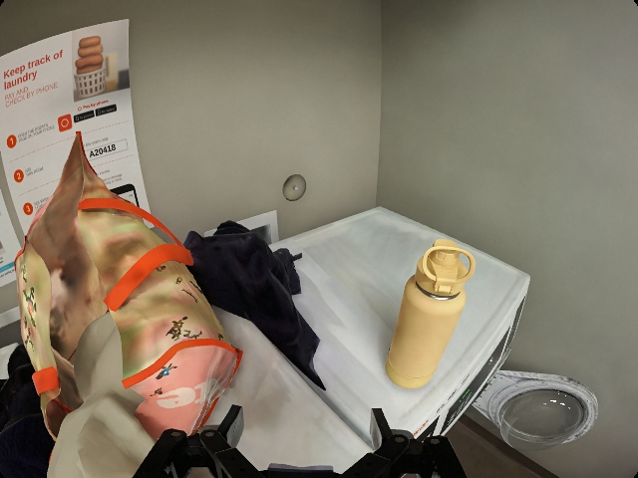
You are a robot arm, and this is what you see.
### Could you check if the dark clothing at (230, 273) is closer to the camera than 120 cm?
yep

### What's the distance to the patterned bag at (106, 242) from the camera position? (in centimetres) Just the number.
35.5

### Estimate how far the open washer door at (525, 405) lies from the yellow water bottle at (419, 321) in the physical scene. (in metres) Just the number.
0.900

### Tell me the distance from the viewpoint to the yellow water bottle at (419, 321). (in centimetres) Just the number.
33.1

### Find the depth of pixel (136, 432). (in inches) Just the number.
7.0

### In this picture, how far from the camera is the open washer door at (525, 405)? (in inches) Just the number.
26.7

